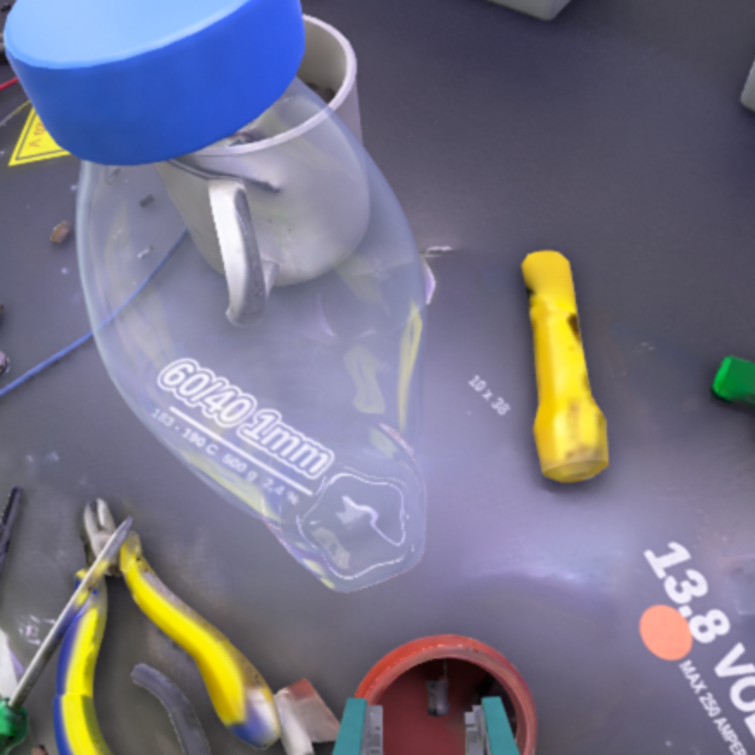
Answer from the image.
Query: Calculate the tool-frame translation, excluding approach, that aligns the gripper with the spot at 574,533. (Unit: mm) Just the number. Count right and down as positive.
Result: 58, -11
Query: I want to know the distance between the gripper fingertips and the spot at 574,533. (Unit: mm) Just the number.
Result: 123
